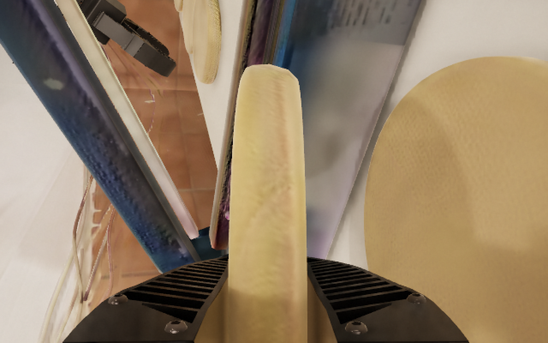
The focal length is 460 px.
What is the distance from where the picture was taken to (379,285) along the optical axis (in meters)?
0.11

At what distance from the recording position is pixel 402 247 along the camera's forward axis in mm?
224

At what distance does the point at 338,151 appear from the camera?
0.922ft

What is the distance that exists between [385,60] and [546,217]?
0.13 meters

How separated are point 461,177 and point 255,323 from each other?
0.12 metres

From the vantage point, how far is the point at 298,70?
242mm

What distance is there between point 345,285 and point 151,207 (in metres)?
0.21

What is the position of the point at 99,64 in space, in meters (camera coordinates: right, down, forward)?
(-0.090, -0.055, 0.238)

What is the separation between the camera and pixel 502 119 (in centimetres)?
16.5

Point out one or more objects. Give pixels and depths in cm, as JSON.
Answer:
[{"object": "yellow dough disc", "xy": [255, 184], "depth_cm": 10.9}]

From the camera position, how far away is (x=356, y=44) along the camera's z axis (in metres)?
0.24

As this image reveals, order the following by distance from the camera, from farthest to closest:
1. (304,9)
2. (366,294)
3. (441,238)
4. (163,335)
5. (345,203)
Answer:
1. (345,203)
2. (304,9)
3. (441,238)
4. (366,294)
5. (163,335)

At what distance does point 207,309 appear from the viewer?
0.301ft

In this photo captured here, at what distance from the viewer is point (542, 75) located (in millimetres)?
150

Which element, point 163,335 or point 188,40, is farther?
point 188,40

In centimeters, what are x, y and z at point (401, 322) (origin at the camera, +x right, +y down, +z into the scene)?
(2.3, 2.8, 8.5)

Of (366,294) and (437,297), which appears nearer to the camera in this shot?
(366,294)

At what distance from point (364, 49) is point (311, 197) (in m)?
0.10
